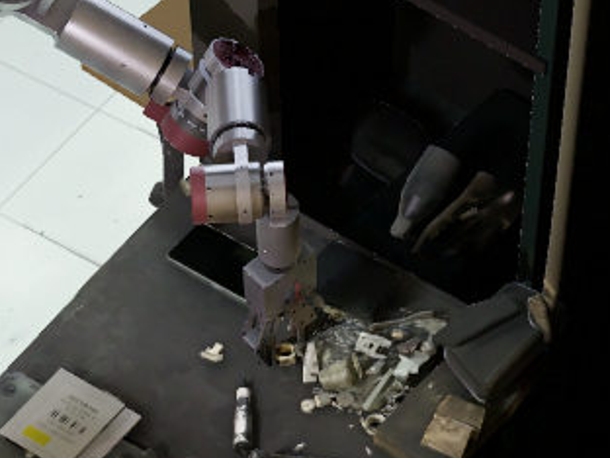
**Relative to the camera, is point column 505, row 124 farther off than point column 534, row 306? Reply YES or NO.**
YES

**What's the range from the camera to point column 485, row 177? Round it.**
3.1 m

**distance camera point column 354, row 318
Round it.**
3.0 m

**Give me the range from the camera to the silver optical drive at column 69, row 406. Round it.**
2.9 m

